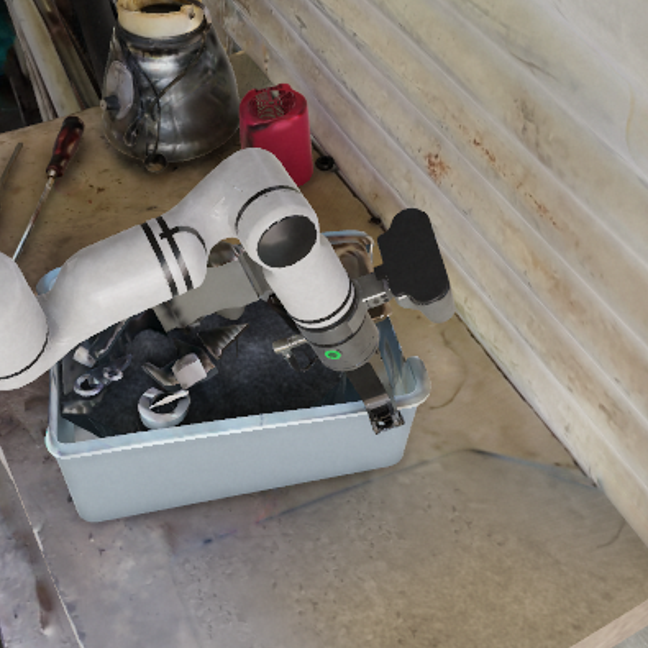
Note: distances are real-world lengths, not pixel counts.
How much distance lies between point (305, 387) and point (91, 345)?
23.3cm

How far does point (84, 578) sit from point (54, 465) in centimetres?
14.5

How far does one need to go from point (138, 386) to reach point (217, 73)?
1.783 ft

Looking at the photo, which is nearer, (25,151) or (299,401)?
(299,401)

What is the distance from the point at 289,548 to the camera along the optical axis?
110.2cm

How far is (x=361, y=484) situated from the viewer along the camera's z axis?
115.4 cm

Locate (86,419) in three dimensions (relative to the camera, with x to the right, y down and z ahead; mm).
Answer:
(-236, 94, 1129)

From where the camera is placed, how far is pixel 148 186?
4.937 feet

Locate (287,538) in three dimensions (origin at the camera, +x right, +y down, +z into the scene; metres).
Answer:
(-0.035, 0.210, 1.110)

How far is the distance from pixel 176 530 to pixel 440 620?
0.273 m

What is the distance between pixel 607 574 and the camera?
3.519 ft

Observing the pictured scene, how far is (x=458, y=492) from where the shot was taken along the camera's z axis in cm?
114.4

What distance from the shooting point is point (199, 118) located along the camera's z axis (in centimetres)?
150.4

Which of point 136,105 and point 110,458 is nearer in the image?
point 110,458

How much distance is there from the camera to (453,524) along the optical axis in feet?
3.666

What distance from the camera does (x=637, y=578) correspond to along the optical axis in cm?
106.9

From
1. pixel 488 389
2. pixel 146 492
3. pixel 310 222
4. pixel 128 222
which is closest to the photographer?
pixel 310 222

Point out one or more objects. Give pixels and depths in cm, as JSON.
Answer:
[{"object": "long screwdriver", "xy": [64, 146], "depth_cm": 152.2}, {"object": "metal scrap", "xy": [186, 363], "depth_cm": 108.4}, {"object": "red plastic motor cover", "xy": [273, 135], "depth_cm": 143.2}]
